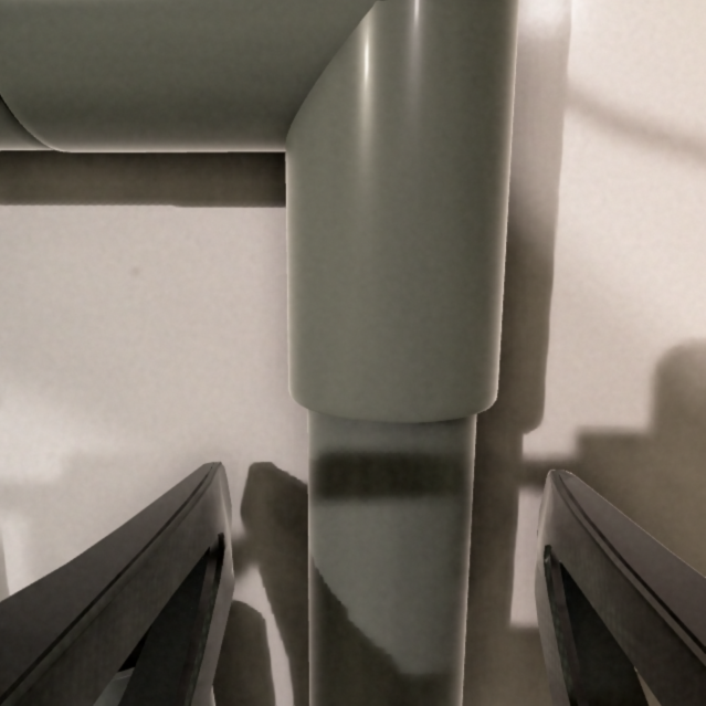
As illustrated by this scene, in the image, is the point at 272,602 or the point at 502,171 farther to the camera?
the point at 272,602

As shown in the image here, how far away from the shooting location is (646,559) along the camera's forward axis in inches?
2.67

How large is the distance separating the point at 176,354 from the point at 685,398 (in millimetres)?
95

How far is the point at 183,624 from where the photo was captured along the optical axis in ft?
0.283

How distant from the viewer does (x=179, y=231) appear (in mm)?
102

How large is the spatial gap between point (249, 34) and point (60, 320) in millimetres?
67

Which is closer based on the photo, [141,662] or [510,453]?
[141,662]

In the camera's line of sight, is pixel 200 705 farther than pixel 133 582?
Yes

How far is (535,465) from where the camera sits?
10.6cm

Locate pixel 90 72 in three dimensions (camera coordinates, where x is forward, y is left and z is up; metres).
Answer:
(0.070, 0.033, 0.035)

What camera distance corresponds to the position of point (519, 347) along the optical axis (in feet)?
0.337

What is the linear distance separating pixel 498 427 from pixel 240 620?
66 mm

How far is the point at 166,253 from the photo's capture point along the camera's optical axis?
0.103m

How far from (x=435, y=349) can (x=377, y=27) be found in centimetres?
3.8

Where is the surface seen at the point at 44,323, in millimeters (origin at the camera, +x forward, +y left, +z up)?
(107, 59, 6)

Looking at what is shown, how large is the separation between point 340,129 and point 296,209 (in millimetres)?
12

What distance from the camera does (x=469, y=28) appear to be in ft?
0.215

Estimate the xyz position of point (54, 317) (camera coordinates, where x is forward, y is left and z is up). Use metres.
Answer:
(0.107, 0.057, 0.007)

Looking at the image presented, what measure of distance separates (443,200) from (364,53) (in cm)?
1.9

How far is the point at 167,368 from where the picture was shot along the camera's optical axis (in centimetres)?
10.7

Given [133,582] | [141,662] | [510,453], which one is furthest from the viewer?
[510,453]

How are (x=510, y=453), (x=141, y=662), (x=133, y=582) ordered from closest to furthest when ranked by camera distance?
(x=133, y=582) < (x=141, y=662) < (x=510, y=453)

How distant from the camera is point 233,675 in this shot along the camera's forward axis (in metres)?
0.118
